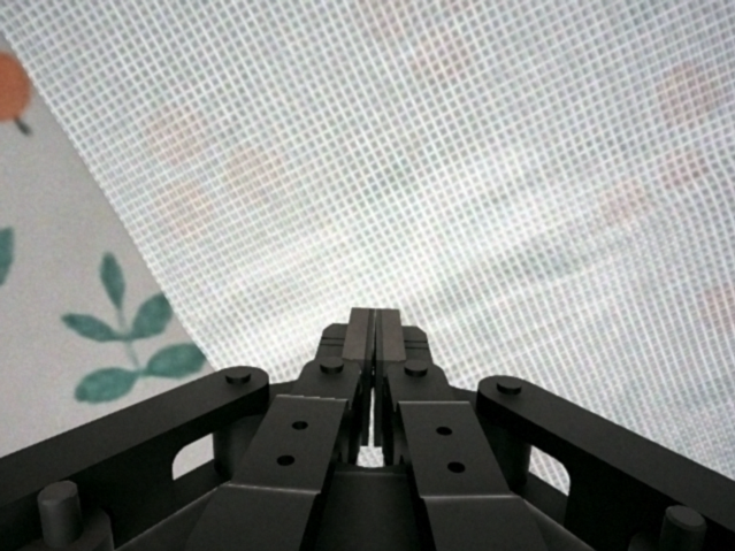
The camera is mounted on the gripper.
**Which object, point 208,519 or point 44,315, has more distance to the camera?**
point 44,315

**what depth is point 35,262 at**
20.3 cm

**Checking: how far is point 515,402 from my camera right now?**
10.4 cm

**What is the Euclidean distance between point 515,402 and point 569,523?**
2.2 cm

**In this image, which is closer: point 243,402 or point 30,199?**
point 243,402

